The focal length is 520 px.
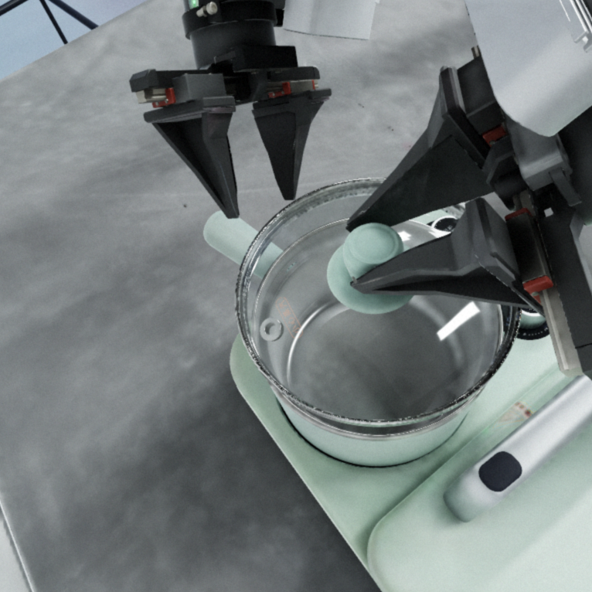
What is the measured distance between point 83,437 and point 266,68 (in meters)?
0.35

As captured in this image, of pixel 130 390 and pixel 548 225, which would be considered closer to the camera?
pixel 548 225

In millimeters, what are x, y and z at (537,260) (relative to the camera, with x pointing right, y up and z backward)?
(85, 13, -181)

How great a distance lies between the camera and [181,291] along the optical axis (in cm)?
52.4

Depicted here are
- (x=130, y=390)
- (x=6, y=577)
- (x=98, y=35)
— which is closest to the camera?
(x=6, y=577)

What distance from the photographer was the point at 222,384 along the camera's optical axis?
46.9 centimetres

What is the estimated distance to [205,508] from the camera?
418 mm

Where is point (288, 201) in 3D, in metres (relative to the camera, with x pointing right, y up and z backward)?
(-0.008, 0.104, -0.564)

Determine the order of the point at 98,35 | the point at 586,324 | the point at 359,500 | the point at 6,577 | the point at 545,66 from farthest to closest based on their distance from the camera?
the point at 98,35, the point at 6,577, the point at 359,500, the point at 586,324, the point at 545,66

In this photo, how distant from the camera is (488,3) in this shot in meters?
0.14

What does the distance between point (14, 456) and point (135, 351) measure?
137mm

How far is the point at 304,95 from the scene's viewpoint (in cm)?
37.6

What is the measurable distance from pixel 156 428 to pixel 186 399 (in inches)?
1.41

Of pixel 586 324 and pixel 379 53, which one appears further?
pixel 379 53

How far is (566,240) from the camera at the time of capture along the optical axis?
0.601ft

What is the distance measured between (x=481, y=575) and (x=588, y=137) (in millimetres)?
247

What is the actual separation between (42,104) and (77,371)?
41.2 centimetres

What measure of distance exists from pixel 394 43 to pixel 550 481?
1.865 ft

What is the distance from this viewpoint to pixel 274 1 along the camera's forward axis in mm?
333

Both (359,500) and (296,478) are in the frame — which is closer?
(359,500)

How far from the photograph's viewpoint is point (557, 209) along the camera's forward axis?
0.19 metres

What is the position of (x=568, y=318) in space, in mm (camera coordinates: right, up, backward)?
(91, -8, -172)

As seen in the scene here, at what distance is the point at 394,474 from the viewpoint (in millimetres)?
359
